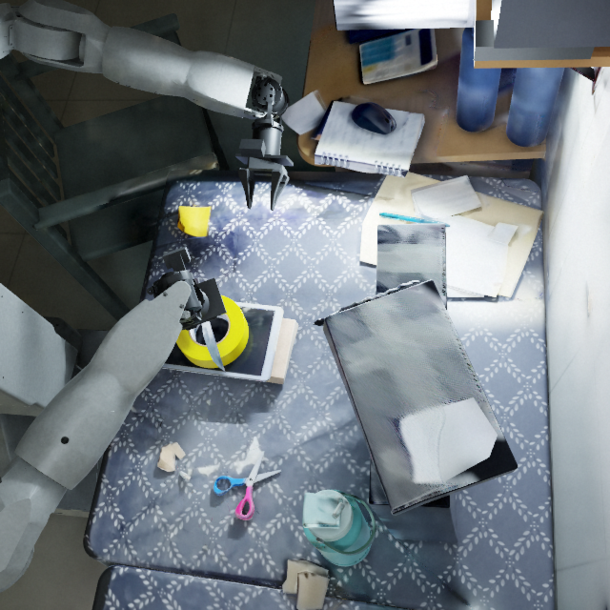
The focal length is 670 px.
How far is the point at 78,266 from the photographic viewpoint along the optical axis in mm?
1796

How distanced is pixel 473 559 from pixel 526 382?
33.0cm

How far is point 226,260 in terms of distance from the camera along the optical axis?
1437mm

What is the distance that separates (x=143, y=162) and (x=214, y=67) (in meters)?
0.728

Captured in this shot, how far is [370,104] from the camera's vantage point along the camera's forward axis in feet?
4.605

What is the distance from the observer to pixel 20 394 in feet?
4.395

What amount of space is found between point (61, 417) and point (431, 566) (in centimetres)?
65.2

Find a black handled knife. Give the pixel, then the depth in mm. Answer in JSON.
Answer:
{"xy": [212, 351], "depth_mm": 1224}

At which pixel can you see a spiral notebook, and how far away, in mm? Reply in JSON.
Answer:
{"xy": [335, 136], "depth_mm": 1428}

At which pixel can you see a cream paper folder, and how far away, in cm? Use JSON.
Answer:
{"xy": [519, 251], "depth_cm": 134.1}

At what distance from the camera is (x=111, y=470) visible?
1278 mm

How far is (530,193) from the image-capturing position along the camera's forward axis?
1396 millimetres

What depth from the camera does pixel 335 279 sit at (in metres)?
1.383

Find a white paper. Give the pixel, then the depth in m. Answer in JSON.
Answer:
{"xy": [466, 198], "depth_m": 1.398}

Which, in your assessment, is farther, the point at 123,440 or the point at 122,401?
the point at 123,440

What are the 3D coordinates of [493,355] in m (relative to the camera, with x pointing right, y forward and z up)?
(0.355, 1.264, -0.096)

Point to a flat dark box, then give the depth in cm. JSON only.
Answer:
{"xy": [407, 346], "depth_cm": 92.2}

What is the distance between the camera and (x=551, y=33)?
2.816ft

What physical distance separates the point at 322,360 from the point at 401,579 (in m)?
0.421

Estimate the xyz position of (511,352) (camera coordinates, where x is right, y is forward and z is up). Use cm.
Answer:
(38.9, 126.2, -8.9)

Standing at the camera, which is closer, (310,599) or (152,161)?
(310,599)

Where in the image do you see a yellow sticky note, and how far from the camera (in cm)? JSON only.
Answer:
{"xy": [193, 218], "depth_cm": 148.0}

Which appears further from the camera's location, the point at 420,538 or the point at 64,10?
the point at 64,10
